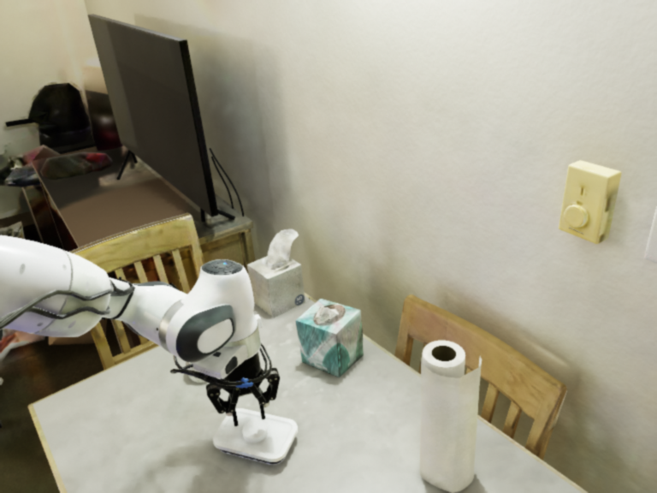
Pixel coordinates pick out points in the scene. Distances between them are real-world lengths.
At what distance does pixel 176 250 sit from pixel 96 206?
795 millimetres

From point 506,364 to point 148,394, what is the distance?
81.2 centimetres

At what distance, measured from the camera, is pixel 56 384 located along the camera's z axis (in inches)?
96.82

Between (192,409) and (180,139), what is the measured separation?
3.895 ft

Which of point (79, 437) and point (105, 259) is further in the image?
point (105, 259)

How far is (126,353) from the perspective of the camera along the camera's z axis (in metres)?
1.79

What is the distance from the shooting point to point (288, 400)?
1230 mm

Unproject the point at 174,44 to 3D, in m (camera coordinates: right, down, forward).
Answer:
(-0.513, -0.670, 1.806)

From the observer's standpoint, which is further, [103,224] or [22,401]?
[22,401]

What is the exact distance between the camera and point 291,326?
1.47m

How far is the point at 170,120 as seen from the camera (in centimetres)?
210.6

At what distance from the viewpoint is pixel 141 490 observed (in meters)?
1.05

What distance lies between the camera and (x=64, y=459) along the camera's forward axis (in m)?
1.13

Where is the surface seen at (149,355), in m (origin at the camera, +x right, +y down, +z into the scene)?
(-0.463, 0.282, 1.403)

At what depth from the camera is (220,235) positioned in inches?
82.80

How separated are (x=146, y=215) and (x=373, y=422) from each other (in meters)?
1.50

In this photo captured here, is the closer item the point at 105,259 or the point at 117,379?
the point at 117,379
